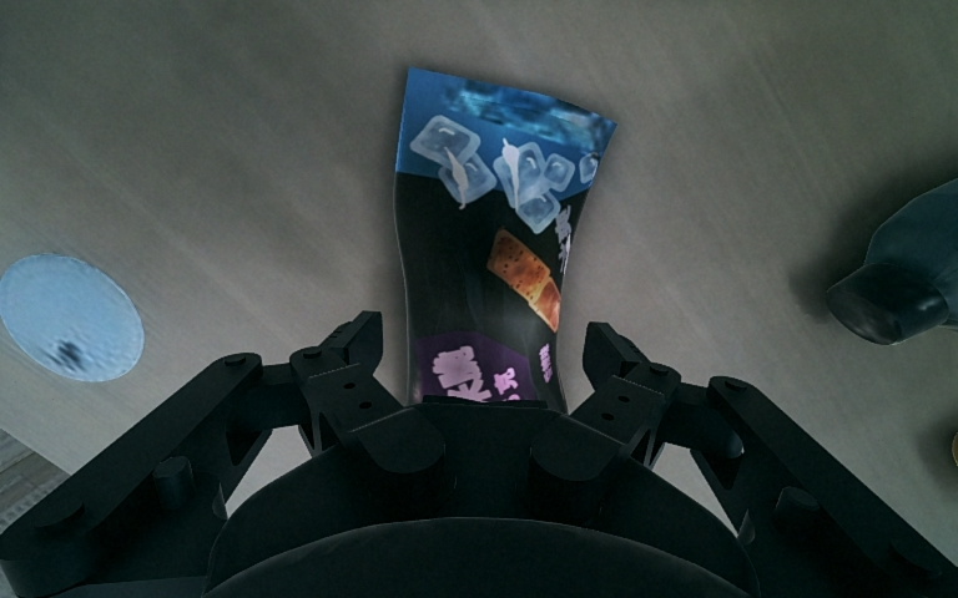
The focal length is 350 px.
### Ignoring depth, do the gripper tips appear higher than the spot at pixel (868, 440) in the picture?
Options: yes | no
yes

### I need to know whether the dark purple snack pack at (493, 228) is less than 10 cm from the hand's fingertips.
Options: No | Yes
Yes

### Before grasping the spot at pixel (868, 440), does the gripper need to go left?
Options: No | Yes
No

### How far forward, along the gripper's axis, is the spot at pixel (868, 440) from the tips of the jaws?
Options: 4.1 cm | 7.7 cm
4.1 cm

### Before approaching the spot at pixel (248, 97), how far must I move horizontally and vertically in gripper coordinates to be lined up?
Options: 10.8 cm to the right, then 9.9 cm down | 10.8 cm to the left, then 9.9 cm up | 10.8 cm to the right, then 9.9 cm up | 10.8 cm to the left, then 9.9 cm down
10.8 cm to the left, then 9.9 cm up

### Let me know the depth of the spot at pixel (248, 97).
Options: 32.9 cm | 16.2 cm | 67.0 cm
16.2 cm

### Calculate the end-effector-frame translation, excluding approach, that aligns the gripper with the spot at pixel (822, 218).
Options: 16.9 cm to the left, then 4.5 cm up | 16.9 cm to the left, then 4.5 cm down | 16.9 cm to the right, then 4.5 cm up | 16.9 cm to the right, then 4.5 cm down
16.9 cm to the right, then 4.5 cm up

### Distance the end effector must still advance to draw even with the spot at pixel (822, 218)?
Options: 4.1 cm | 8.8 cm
4.1 cm

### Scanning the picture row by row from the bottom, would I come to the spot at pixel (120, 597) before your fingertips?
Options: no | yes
yes

